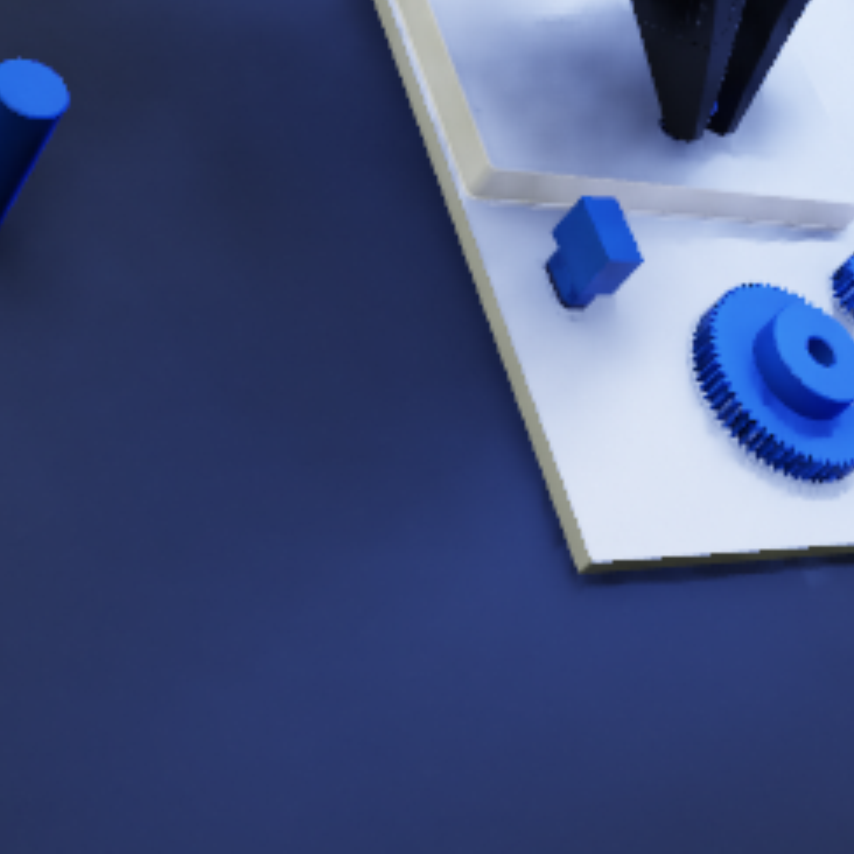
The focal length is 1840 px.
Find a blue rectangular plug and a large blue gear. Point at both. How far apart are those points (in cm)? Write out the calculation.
Blue rectangular plug: pixel (600, 246), depth: about 48.4 cm
Large blue gear: pixel (750, 379), depth: about 51.0 cm
Difference across the image: about 5.6 cm
Depth difference = 51.0 - 48.4 = 2.6 cm
Straight-line distance = sqrt(difference across the image^2 + depth difference^2) = sqrt(5.6^2 + 2.6^2) = 6.2 cm
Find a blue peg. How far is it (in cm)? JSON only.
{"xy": [8, 103], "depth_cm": 37.7}
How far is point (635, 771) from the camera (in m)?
0.427
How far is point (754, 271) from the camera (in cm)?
55.8
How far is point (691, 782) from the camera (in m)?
0.434
